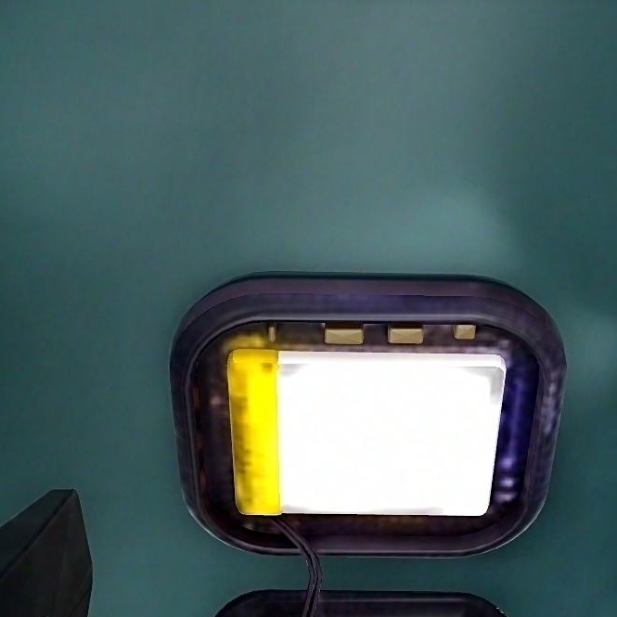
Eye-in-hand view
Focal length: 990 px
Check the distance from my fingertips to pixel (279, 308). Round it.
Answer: 3 cm
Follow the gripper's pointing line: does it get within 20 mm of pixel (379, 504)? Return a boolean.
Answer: true
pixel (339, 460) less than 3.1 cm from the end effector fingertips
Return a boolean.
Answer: true
